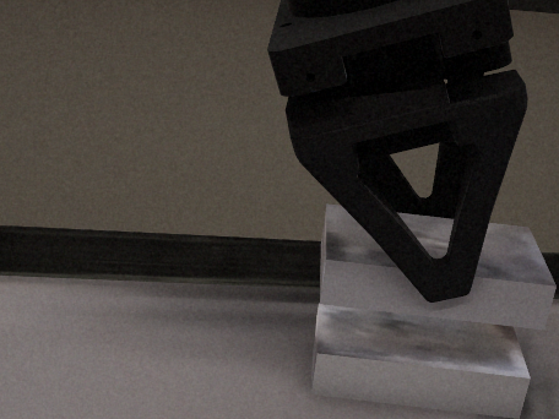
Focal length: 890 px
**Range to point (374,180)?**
I'd say 33.2 centimeters.

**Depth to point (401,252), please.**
28.5 centimeters, roughly.

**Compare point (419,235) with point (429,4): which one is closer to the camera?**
Point (429,4), I think.

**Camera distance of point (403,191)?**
About 33.2 centimeters.

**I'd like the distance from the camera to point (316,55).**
It's roughly 23.8 centimeters from the lens.

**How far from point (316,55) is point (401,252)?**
Somewhere around 7.8 centimeters.

